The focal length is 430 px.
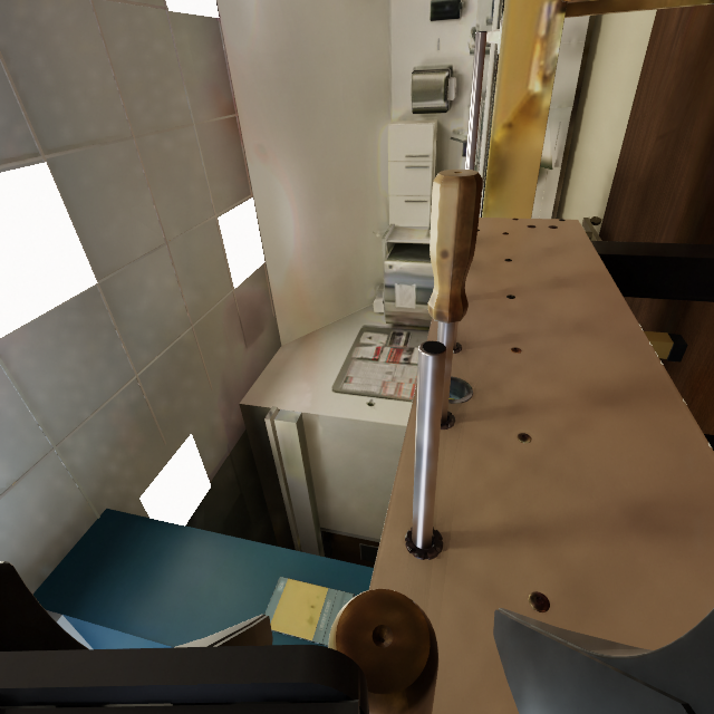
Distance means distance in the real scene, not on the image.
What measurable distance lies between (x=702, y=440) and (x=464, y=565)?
11.22 inches

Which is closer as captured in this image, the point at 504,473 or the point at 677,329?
the point at 504,473

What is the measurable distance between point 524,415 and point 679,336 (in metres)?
1.56

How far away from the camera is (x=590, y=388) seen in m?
0.50

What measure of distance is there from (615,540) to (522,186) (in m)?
1.35

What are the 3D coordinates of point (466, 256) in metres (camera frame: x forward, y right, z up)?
(0.348, 0.089, 0.082)

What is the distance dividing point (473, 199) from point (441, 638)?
0.31 metres

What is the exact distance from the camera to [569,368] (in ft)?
1.75

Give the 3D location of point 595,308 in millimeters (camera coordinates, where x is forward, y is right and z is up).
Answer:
(659, 366, 75)

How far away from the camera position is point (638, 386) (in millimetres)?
496

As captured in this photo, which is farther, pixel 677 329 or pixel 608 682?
pixel 677 329

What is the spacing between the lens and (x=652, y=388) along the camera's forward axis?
0.49m

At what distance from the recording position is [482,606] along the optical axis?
0.30m

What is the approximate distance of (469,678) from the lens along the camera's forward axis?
10.48 inches

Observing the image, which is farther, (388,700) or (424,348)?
(424,348)

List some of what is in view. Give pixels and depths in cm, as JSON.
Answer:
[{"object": "foosball rod", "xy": [436, 364], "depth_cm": 24.1}]

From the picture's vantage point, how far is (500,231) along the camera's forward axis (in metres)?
0.99

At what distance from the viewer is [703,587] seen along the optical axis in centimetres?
30.5
